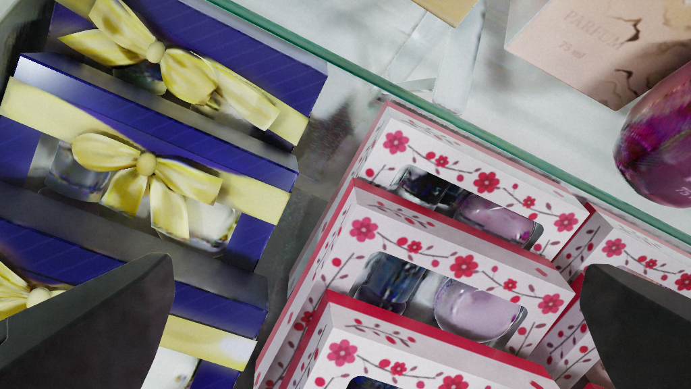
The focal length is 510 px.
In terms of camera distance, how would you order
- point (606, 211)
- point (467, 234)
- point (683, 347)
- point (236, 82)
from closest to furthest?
point (683, 347), point (236, 82), point (467, 234), point (606, 211)

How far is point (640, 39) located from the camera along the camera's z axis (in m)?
0.218

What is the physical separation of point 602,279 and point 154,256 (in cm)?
8.9

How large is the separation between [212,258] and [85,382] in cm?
24.0

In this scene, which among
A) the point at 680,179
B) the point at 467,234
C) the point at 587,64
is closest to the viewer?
the point at 680,179

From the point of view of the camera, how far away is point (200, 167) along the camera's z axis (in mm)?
300

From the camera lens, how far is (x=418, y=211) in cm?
34.5

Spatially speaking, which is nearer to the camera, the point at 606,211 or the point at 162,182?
the point at 162,182

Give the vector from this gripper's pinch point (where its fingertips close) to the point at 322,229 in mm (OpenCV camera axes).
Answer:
(-24, 8, 277)

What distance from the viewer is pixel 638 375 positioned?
9.0cm

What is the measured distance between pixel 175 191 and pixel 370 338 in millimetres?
141

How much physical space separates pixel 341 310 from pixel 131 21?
20.6 centimetres

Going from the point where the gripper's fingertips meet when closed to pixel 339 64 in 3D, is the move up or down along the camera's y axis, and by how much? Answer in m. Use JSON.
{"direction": "up", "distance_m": 0.071}

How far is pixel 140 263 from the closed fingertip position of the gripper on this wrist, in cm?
4.8

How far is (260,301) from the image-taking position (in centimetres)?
28.5

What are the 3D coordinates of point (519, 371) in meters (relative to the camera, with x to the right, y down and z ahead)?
(0.115, 0.116, 0.338)

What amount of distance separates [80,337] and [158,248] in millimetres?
228

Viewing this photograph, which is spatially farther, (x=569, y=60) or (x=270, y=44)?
(x=270, y=44)

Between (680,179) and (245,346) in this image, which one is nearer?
(680,179)

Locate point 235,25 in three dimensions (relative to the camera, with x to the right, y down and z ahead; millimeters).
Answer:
(-68, -105, 320)

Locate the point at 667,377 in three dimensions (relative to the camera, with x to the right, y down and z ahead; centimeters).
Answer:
(5.2, 3.0, 8.3)

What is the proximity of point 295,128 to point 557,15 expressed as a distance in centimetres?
17.8

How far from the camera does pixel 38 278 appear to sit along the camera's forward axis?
0.831 ft

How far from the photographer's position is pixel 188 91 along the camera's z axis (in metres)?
0.319

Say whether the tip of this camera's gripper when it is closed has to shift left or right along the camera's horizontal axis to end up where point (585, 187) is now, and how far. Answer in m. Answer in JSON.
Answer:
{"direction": "right", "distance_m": 0.101}

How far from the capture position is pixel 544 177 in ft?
1.327

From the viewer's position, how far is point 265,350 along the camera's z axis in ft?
1.264
